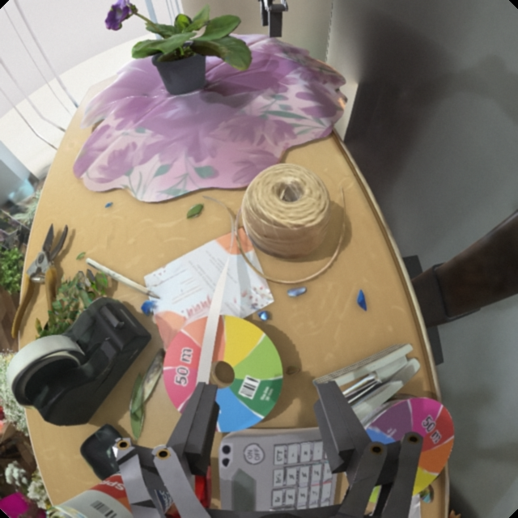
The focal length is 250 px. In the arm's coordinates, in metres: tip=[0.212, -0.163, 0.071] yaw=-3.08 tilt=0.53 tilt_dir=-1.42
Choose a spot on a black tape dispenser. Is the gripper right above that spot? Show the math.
Black tape dispenser: pixel (67, 402)
Where the gripper would land: (268, 380)
Gap right in the image: about -0.208 m
Gap up in the image: about -0.048 m
Image right, in the arm's axes = (cos(yaw), sin(yaw)) = (cos(-3.08), sin(-3.08)) = (-0.998, -0.062)
Image up, in the arm's axes = (-sin(yaw), cos(yaw)) = (0.062, -0.998)
Move = gap right * image right + gap up * image up = -0.208 * (-0.998, -0.062) + (-0.048) * (0.062, -0.998) = (0.205, 0.061) m
Goal = tip + move = (0.212, -0.163) + (0.205, 0.061) = (0.417, -0.102) m
Distance to move = sqrt(0.205^2 + 0.061^2) = 0.214 m
Lined up (within 0.02 m)? 0.214 >= 0.02, so no
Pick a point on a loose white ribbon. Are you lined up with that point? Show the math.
Loose white ribbon: pixel (203, 375)
Where the gripper would land: (268, 380)
Gap right in the image: about -0.061 m
Gap up in the image: about 0.004 m
Image right, in the arm's axes = (cos(yaw), sin(yaw)) = (cos(-3.08), sin(-3.08)) = (-0.998, -0.062)
Image up, in the arm's axes = (-sin(yaw), cos(yaw)) = (0.062, -0.998)
Move = gap right * image right + gap up * image up = -0.061 * (-0.998, -0.062) + 0.004 * (0.062, -0.998) = (0.061, 0.000) m
Goal = tip + move = (0.212, -0.163) + (0.061, 0.000) = (0.273, -0.163) m
Distance to move = sqrt(0.061^2 + 0.000^2) = 0.061 m
Lined up (within 0.02 m)? 0.061 >= 0.02, so no
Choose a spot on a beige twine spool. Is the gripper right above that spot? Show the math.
Beige twine spool: pixel (287, 210)
Where the gripper would land: (268, 380)
Gap right in the image: about 0.020 m
Gap up in the image: about 0.152 m
Image right, in the arm's axes = (cos(yaw), sin(yaw)) = (cos(-3.08), sin(-3.08)) = (-0.998, -0.062)
Image up, in the arm's axes = (-sin(yaw), cos(yaw)) = (0.062, -0.998)
Move = gap right * image right + gap up * image up = 0.020 * (-0.998, -0.062) + 0.152 * (0.062, -0.998) = (-0.011, -0.153) m
Goal = tip + move = (0.212, -0.163) + (-0.011, -0.153) = (0.201, -0.316) m
Distance to move = sqrt((-0.011)^2 + (-0.153)^2) = 0.153 m
Lined up (within 0.02 m)? 0.153 >= 0.02, so no
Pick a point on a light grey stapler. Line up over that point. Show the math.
Light grey stapler: pixel (382, 375)
Where the gripper would land: (268, 380)
Gap right in the image: about 0.119 m
Gap up in the image: about -0.006 m (measured in the arm's xy plane; from this camera angle, the point appears above the landing spot)
Image right, in the arm's axes = (cos(yaw), sin(yaw)) = (cos(-3.08), sin(-3.08)) = (-0.998, -0.062)
Image up, in the arm's axes = (-sin(yaw), cos(yaw)) = (0.062, -0.998)
Move = gap right * image right + gap up * image up = 0.119 * (-0.998, -0.062) + (-0.006) * (0.062, -0.998) = (-0.119, -0.001) m
Goal = tip + move = (0.212, -0.163) + (-0.119, -0.001) = (0.093, -0.164) m
Distance to move = sqrt((-0.119)^2 + (-0.001)^2) = 0.119 m
Lined up to begin with (within 0.02 m)? 0.119 >= 0.02, so no
